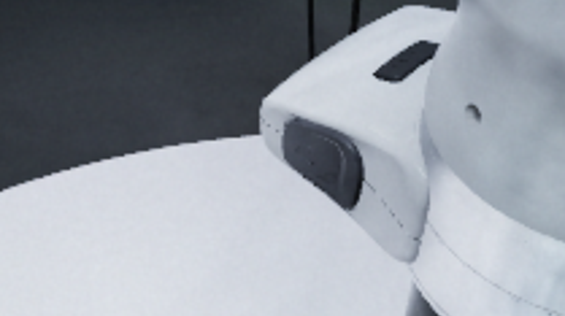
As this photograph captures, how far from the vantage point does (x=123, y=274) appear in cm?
53.7

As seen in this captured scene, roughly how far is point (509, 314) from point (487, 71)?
0.196 ft

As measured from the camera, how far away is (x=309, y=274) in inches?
21.15

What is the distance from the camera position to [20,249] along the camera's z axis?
552 mm

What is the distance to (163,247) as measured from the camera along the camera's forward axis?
21.77 inches

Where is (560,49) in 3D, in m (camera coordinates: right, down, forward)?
(0.048, -0.018, 0.167)

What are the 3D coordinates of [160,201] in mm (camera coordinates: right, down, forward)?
(-78, 28, 582)

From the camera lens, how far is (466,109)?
0.201m

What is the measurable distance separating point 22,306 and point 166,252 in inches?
3.58

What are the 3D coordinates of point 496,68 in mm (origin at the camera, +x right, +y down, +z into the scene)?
(41, -17, 187)

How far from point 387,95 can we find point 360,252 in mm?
311

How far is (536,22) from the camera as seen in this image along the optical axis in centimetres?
16.8

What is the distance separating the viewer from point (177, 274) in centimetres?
53.7

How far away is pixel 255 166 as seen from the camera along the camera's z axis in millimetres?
604

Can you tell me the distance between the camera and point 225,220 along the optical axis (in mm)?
569
